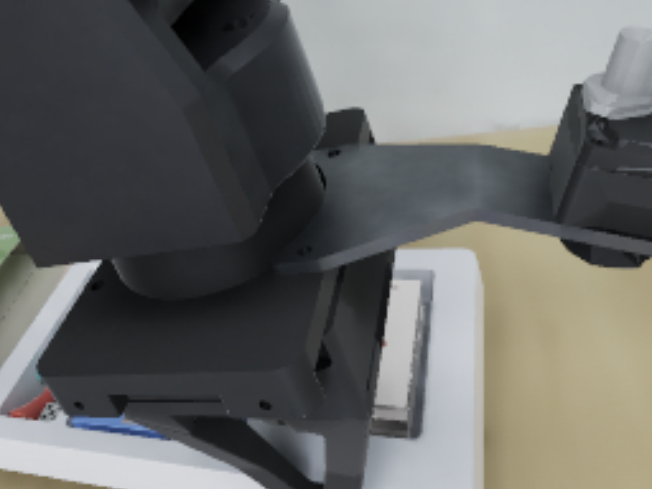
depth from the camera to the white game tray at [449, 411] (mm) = 246
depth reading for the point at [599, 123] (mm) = 146
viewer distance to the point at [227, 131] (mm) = 132
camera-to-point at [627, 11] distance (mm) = 417
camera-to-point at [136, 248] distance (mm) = 145
